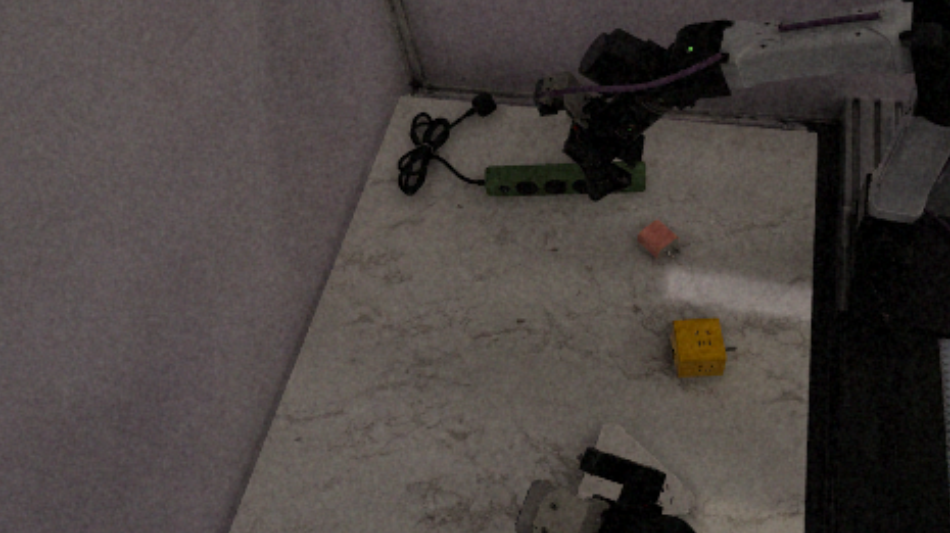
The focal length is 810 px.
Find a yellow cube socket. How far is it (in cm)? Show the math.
Pixel: (697, 344)
Edges: (701, 318), (706, 375)
Span in pixels = √((706 − 701)² + (375 − 318)²) = 57 px
Real span ≈ 7.5 cm
Distance from the camera = focal length × real span / span in pixels = 810 × 7.5 / 57 = 106.6 cm
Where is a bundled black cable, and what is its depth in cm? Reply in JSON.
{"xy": [483, 109], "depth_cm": 141.9}
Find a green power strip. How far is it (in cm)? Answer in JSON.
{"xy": [507, 174], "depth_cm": 129.7}
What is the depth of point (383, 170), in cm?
141.5
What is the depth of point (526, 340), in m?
1.174
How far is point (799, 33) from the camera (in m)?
0.841
